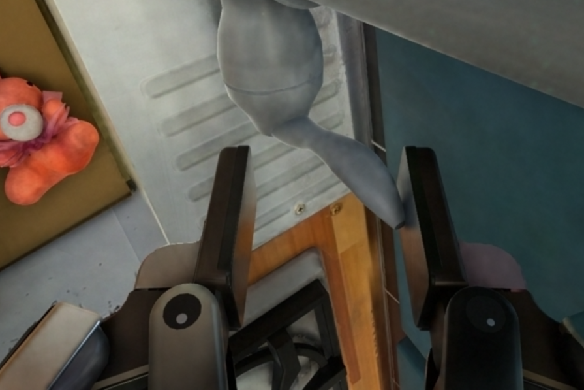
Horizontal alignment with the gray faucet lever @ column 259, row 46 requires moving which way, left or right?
Left.
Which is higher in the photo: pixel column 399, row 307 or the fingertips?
The fingertips.
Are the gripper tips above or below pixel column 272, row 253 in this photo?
Above.
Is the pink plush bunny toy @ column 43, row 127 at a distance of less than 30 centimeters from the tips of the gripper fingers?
Yes.
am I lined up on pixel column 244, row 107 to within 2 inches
Yes.
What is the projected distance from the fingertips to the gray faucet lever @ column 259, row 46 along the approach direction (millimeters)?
Around 29 millimeters.
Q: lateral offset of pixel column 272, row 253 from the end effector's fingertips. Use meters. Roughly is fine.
Left by 0.03 meters.
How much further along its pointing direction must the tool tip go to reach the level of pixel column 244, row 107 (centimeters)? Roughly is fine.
Around 3 centimeters.
